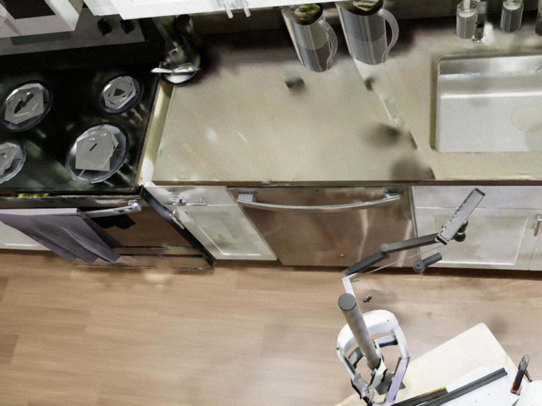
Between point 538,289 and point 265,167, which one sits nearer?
point 265,167

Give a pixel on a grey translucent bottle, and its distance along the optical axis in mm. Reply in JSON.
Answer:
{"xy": [509, 22], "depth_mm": 1944}

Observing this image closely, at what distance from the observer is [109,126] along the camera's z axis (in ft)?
7.433

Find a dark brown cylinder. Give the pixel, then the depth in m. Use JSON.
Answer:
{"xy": [193, 35], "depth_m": 2.226}

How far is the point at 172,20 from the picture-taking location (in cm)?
219.5

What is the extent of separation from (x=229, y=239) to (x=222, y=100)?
657 millimetres

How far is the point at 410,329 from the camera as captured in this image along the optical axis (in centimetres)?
257.2

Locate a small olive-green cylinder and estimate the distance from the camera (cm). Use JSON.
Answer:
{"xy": [478, 32], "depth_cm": 195.8}

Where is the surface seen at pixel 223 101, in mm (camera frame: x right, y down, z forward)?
(-171, -366, 2176)

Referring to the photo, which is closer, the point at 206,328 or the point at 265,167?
the point at 265,167

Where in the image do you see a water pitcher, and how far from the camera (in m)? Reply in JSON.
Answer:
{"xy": [316, 55], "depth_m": 2.027}

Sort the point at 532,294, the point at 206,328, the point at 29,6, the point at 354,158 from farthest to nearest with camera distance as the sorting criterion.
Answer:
the point at 206,328
the point at 532,294
the point at 354,158
the point at 29,6

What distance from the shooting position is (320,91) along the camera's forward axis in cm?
208.3

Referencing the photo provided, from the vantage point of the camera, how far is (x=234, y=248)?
266.7 cm

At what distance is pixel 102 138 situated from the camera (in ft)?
7.323

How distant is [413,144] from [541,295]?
105.5cm

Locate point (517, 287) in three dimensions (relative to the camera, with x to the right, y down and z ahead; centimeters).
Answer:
(103.2, 35.3, 253.1)

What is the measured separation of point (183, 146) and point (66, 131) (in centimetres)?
50.7

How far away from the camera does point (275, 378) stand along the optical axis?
2.631 metres

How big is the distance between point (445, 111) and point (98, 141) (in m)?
1.269

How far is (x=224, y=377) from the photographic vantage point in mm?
2691
